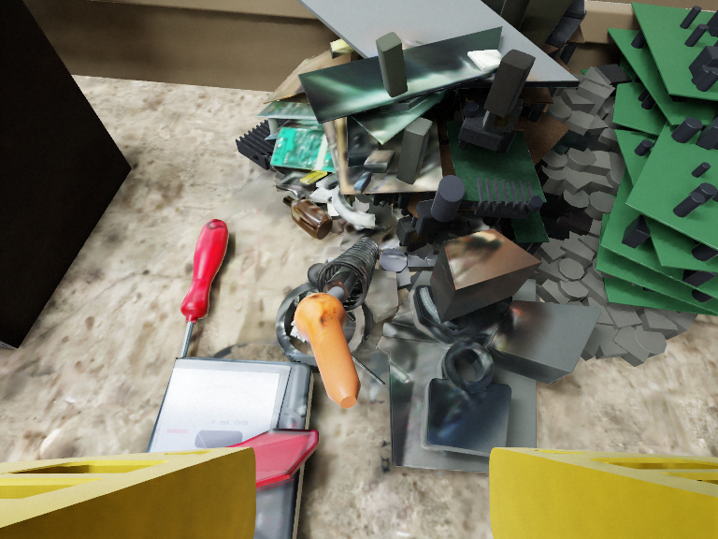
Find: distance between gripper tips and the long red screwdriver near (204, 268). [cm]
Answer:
Looks like 33.3 cm.
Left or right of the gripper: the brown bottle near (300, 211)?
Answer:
Left!
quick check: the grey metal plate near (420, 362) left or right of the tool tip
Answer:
Pretty sure it's right.
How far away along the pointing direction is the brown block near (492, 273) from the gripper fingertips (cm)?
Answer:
The brown block near (492, 273): 21.0 cm.
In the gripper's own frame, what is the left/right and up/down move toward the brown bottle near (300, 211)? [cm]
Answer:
In the gripper frame, pointing the fingers straight at the brown bottle near (300, 211) calls for a shift of 6.4 cm left and 9.0 cm up.
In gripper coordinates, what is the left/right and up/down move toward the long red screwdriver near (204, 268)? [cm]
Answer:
In the tool frame, pointing the fingers straight at the long red screwdriver near (204, 268) calls for a shift of 15.0 cm left and 3.2 cm up.
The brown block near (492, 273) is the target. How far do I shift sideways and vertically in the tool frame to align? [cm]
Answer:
Aligning the claw with the brown block near (492, 273) in gripper coordinates takes 9.4 cm right and 2.9 cm up.
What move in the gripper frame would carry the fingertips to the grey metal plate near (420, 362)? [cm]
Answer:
You'd move 5.2 cm right, 5.2 cm down and 27.1 cm forward.
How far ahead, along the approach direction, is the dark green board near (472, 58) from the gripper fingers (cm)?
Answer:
That'd be 21.4 cm.
